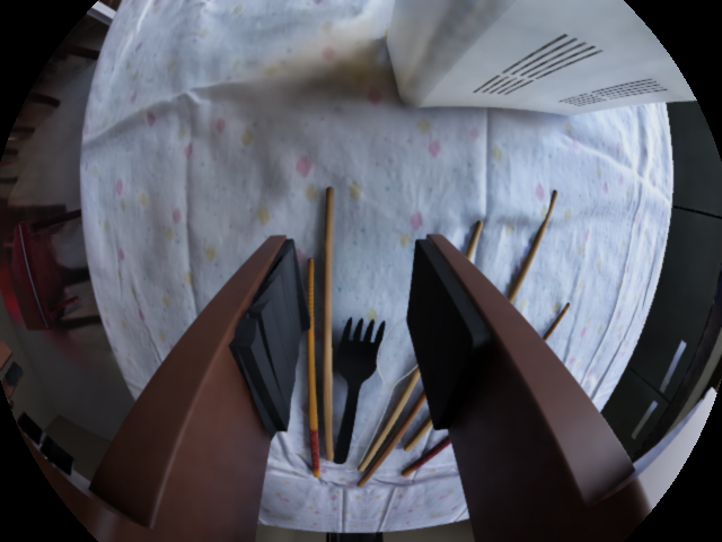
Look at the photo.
Input: How should I move, left or right, to get my gripper in line with the wooden chopstick at pixel x=327, y=294? Tell me briefly.
Output: The wooden chopstick at pixel x=327, y=294? left.
Input: Am I supposed to move up or down in my camera frame to point at the red banded wooden chopstick at pixel x=309, y=366? Tell me briefly.
Output: Go down to aim at the red banded wooden chopstick at pixel x=309, y=366.
Input: Is the gap between the fingertips and the black plastic fork smaller than 0.044 m?
Output: nope
Input: Under 0.3 m from my fingertips to the clear plastic spoon?
Output: yep
Input: What would it take, sideways and vertically, for the arm to point at pixel x=438, y=93? Tell me briefly.
Output: Shift 0.040 m right and 0.062 m up.
Input: Tell me the gap between the fingertips and pixel x=332, y=230. Tell me briefly.
Output: My estimate: 0.079 m.
Input: If the hand keeps moving straight where it points, how far until the fingertips are level with the red banded wooden chopstick at pixel x=309, y=366? Tell me briefly.
Output: The red banded wooden chopstick at pixel x=309, y=366 is 0.058 m ahead.
